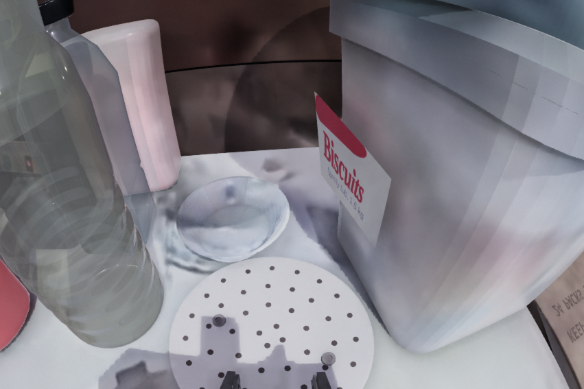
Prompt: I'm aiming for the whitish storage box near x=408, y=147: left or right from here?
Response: right

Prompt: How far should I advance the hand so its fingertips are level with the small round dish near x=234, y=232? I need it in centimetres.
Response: 17.5

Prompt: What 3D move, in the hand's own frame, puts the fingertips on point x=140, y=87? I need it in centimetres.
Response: 14.4 left, then 20.8 up, then 14.1 forward

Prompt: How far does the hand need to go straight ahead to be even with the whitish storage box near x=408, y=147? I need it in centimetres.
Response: 2.1

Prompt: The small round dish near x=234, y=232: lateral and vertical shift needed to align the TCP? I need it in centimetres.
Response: 4.7 left, then 5.8 up

